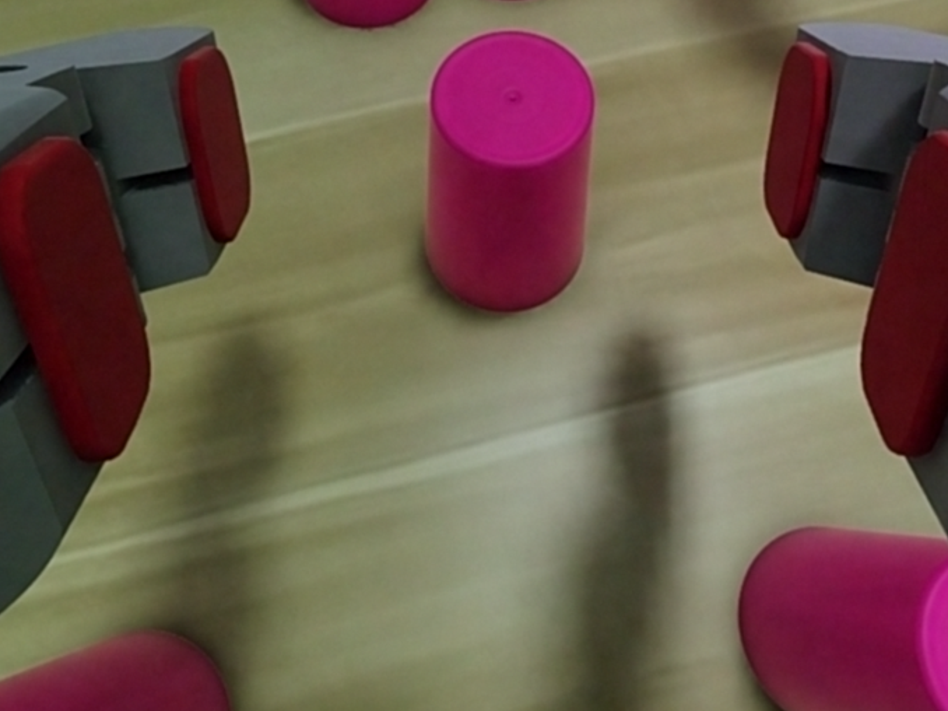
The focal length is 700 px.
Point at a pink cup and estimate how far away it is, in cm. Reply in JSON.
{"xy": [522, 86], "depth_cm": 18.5}
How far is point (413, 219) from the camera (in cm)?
26.5
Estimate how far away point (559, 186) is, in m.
0.19
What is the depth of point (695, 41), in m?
0.30
